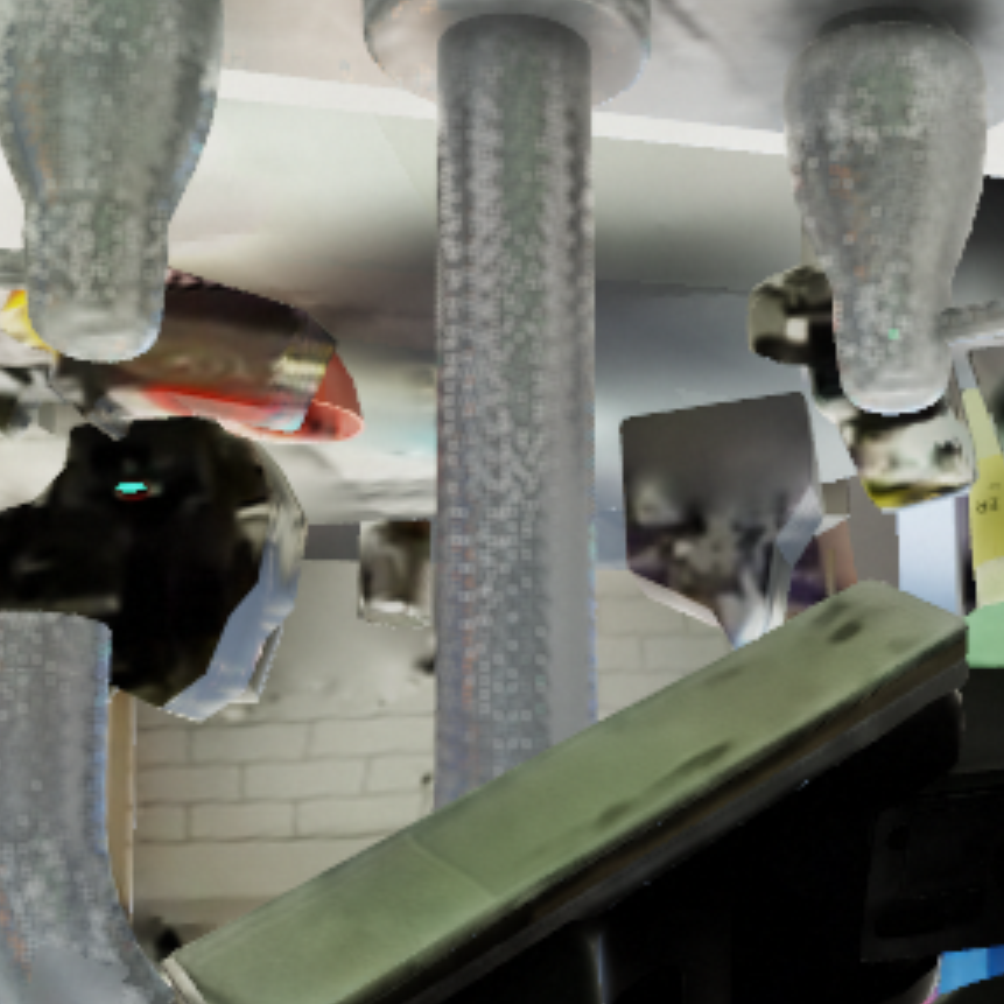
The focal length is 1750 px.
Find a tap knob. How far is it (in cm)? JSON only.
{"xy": [89, 141], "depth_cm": 19.6}
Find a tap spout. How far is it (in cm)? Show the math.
Location: (491, 522)
Edges: (437, 412), (593, 413)
Size in the image = sqrt((593 - 437)^2 + (413 - 412)^2) = 156 px
Real size: about 1.9 cm
Depth = focal length * real size / size in the image = 1750 * 1.9 / 156 = 21.3 cm
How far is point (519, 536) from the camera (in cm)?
20.6
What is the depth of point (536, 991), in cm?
9.2
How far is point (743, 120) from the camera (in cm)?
25.7
